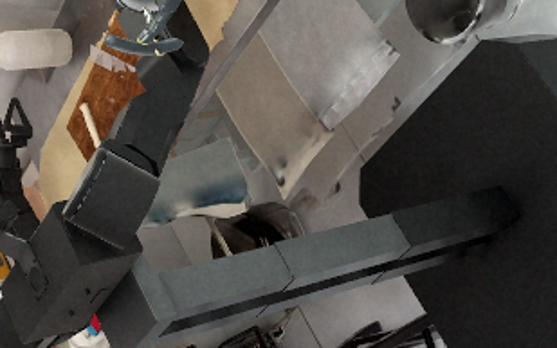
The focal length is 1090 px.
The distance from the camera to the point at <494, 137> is 2.36 meters.
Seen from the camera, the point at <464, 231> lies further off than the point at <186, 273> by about 0.42 meters.
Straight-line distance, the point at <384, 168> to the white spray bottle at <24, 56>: 0.88 meters.
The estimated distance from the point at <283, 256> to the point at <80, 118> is 0.71 meters.
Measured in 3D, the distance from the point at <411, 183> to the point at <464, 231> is 0.35 meters.
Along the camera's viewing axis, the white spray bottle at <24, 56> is 2.33 meters out.
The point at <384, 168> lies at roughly 2.60 meters from the camera.
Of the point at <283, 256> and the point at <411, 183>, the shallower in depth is the point at <283, 256>.
